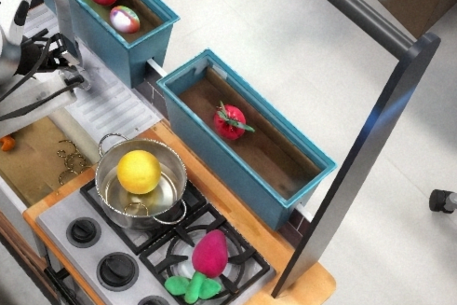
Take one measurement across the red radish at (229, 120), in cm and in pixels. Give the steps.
Actual size ~ 4.3 cm
Edges: (216, 130), (241, 112)
Size in pixels = sqrt((241 - 216)**2 + (130 - 112)**2) = 31 px
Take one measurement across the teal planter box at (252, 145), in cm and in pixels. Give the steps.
Actual size ~ 26.5 cm
Edges: (175, 69), (308, 200)
Size in pixels = sqrt((308 - 175)**2 + (200 - 69)**2) = 187 px
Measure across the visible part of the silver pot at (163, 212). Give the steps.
Actual size ~ 13.6 cm
Edges: (141, 138), (141, 231)
Size in pixels = 231 - 138 = 93 px
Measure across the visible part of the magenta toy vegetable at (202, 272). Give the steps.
Actual size ~ 9.3 cm
Edges: (184, 295), (226, 245)
Size in pixels = sqrt((226 - 184)**2 + (295 - 245)**2) = 65 px
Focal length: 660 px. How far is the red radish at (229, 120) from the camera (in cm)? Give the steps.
Depth = focal length * actual size / size in pixels = 660 * 4.3 / 31 = 91.5 cm
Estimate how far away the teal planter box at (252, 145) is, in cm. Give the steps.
Depth = focal length * actual size / size in pixels = 660 * 26.5 / 187 = 93.5 cm
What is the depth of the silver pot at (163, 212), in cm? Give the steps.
Depth = focal length * actual size / size in pixels = 660 * 13.6 / 93 = 96.5 cm
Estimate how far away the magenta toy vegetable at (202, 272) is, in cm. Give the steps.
Depth = focal length * actual size / size in pixels = 660 * 9.3 / 65 = 94.4 cm
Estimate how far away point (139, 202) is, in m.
0.970
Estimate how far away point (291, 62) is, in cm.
194.6
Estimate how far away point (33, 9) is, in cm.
117.6
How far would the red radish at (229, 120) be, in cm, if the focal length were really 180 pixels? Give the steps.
Depth = focal length * actual size / size in pixels = 180 * 4.3 / 31 = 25.0 cm
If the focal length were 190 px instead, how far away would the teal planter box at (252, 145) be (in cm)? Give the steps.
Depth = focal length * actual size / size in pixels = 190 * 26.5 / 187 = 26.9 cm
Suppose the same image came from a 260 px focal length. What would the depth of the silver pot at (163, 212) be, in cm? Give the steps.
Depth = focal length * actual size / size in pixels = 260 * 13.6 / 93 = 38.0 cm
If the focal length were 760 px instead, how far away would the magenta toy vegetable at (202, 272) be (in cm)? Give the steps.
Depth = focal length * actual size / size in pixels = 760 * 9.3 / 65 = 108.7 cm
